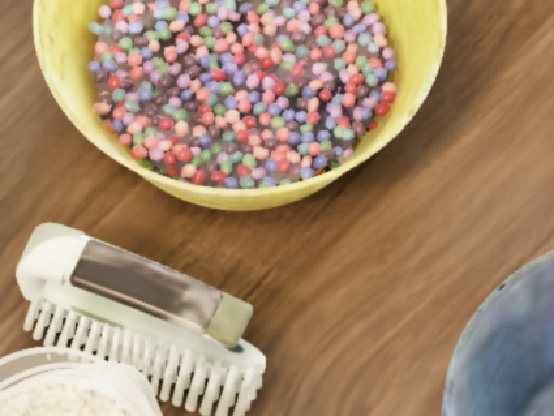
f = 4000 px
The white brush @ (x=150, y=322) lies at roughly 165 centimeters from the camera.
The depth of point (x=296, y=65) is 172 centimeters.
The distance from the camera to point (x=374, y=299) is 170 centimeters.
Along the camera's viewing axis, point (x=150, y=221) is 172 centimeters out.
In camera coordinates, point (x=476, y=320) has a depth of 162 centimeters.
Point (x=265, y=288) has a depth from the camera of 170 centimeters.
